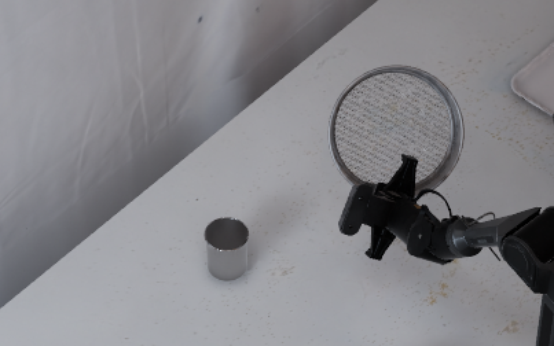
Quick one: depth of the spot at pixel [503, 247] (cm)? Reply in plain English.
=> I'd say 402 centimeters.
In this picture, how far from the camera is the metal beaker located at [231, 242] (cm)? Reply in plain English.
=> It's about 455 centimeters away.
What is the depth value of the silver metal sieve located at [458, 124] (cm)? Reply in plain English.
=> 443 centimeters or so.
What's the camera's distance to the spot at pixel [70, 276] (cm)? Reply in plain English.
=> Estimated at 454 centimeters.
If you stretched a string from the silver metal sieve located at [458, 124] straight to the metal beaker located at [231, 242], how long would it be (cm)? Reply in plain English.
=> 41 centimeters
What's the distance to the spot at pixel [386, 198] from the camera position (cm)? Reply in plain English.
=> Its depth is about 432 centimeters.
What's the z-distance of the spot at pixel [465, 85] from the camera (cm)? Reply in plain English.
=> The camera is 481 centimeters from the spot at pixel [465, 85].
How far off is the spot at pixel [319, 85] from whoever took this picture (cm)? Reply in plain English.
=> I'd say 481 centimeters.
